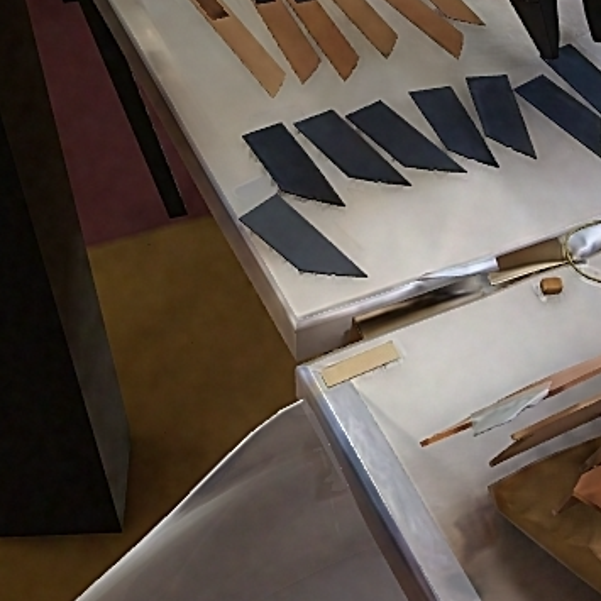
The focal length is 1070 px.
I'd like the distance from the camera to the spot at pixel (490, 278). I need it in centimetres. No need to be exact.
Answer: 49
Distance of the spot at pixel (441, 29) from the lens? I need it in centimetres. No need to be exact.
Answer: 61
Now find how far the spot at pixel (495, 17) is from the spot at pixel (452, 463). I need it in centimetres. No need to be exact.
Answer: 31
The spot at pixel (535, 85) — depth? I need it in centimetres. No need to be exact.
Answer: 58
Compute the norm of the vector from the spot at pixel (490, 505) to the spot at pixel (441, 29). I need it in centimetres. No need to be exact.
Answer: 31
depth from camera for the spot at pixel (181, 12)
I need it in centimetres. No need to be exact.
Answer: 62
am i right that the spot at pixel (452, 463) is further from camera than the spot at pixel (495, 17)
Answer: No.
